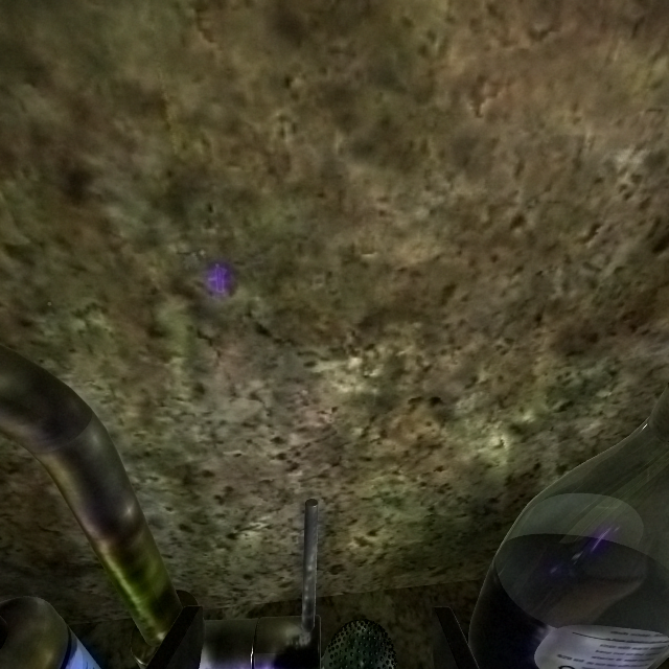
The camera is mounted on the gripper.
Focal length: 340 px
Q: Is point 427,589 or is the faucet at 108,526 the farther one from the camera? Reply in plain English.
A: Point 427,589, I'd say.
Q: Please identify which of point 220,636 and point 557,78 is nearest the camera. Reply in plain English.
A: Should be point 557,78.
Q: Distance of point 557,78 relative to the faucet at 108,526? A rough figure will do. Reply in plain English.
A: Straight line: 26cm.
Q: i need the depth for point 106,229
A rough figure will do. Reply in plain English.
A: It's about 15cm away.
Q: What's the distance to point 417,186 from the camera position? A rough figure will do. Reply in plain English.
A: It's 15cm away.
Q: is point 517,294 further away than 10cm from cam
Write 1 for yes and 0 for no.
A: 1
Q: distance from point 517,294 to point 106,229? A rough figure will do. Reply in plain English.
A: I'd say 20cm.
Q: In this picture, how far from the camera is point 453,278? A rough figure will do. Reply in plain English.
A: Point 453,278 sits about 18cm away.
